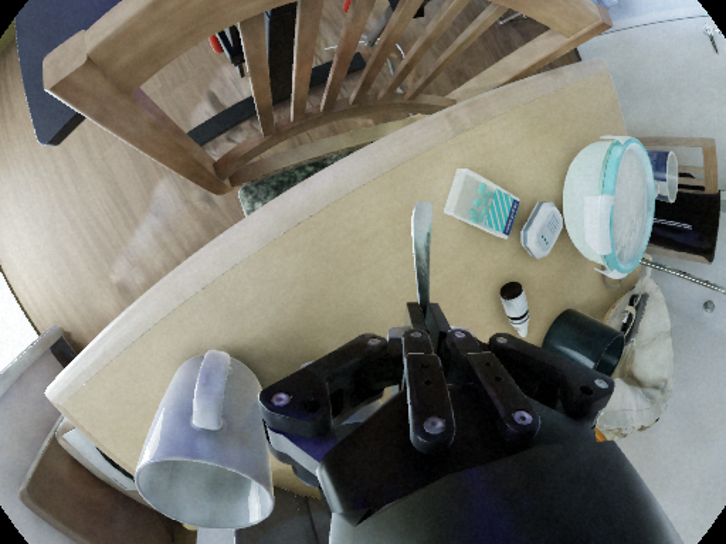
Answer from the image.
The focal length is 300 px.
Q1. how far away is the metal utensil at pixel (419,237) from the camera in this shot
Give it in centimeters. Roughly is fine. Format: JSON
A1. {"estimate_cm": 16}

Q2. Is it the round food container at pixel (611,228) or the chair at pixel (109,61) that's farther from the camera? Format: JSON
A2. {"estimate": "round food container"}

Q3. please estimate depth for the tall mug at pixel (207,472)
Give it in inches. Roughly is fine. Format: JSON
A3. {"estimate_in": 7}

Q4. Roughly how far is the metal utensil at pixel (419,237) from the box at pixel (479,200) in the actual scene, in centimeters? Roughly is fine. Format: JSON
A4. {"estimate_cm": 12}

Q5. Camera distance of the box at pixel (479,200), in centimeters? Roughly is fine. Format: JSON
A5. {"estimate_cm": 24}

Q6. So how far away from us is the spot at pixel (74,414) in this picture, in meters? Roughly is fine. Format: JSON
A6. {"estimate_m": 0.19}

